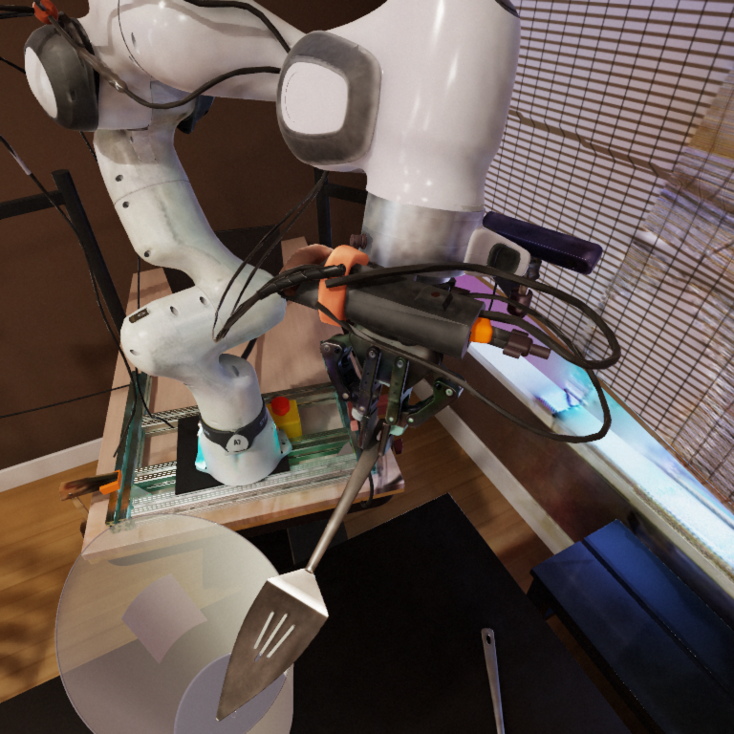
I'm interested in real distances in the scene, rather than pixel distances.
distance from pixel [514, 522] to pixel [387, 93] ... 168.0 centimeters
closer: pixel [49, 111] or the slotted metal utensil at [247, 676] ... The slotted metal utensil at [247, 676]
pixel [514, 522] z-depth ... 172.6 centimeters
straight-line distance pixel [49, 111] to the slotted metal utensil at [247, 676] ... 62.4 centimeters
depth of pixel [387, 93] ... 30.7 centimeters
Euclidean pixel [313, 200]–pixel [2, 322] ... 108.8 centimeters
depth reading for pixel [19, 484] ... 183.7 centimeters
